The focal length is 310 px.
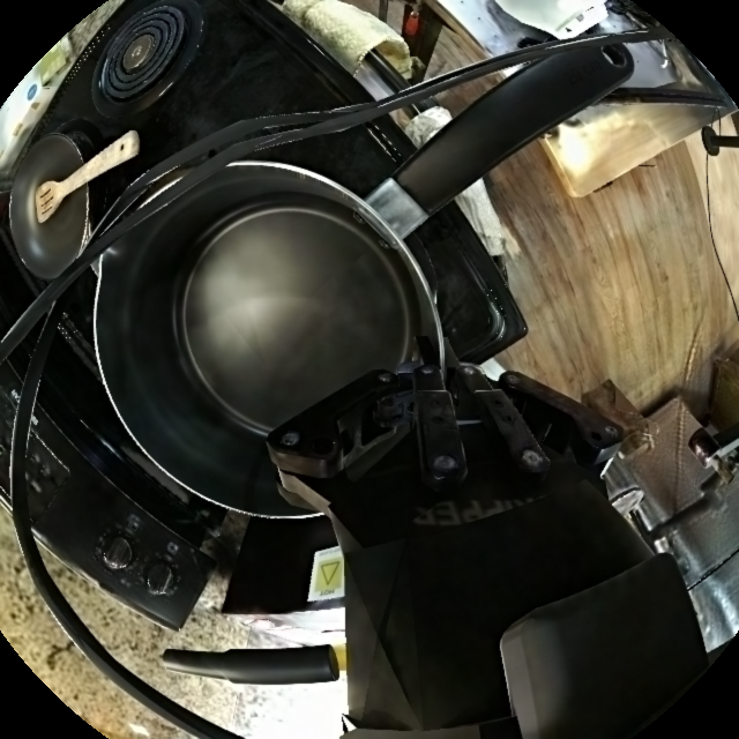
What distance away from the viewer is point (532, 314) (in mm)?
1268

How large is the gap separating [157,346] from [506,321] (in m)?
0.357

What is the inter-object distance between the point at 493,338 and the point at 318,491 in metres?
0.330

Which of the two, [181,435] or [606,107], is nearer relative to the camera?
[181,435]

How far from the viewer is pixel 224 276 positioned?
0.686 ft

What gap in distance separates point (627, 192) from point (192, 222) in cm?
168.6

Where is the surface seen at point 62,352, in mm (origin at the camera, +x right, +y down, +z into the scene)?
(-522, -29, 347)

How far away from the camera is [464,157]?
0.113 m

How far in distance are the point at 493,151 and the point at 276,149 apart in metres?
0.254

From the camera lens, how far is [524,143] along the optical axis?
0.102 m

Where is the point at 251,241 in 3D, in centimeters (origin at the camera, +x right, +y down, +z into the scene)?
(-8.5, -9.1, 19.9)

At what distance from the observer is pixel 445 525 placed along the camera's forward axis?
2.56 inches

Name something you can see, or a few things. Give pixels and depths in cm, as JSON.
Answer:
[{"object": "wooden utensil", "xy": [120, 155], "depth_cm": 18.0}]

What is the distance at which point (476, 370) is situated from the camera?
12.8 centimetres

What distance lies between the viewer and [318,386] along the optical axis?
0.242 m

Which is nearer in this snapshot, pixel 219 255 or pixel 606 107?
pixel 219 255

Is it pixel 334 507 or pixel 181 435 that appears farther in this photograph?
pixel 181 435

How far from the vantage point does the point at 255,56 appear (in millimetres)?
198
